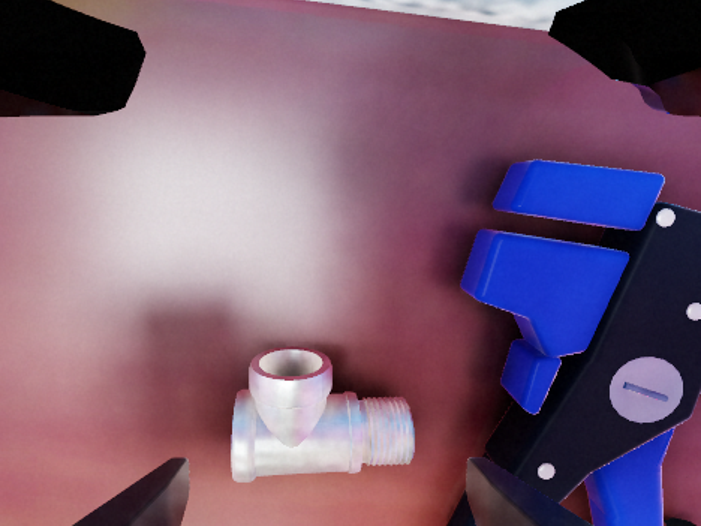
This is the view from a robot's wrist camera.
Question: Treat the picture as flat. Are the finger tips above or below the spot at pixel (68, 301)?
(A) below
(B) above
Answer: A

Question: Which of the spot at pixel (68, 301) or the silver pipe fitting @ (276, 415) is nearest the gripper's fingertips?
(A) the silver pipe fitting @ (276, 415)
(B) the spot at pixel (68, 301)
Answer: A

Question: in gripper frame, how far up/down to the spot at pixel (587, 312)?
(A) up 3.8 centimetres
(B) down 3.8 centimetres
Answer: A

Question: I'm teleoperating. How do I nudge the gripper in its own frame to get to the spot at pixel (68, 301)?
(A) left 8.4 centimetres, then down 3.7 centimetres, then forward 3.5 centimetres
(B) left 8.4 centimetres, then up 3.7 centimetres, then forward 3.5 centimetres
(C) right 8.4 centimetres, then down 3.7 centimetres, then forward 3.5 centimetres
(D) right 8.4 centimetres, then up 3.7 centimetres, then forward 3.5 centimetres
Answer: B

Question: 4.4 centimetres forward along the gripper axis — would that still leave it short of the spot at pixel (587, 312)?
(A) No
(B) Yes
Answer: A

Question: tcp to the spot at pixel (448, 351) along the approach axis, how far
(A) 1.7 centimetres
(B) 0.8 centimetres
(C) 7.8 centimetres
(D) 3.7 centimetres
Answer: D

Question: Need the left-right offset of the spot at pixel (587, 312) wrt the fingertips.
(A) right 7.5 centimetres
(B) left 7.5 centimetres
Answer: A

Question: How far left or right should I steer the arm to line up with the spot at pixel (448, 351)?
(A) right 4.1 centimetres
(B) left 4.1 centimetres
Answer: A

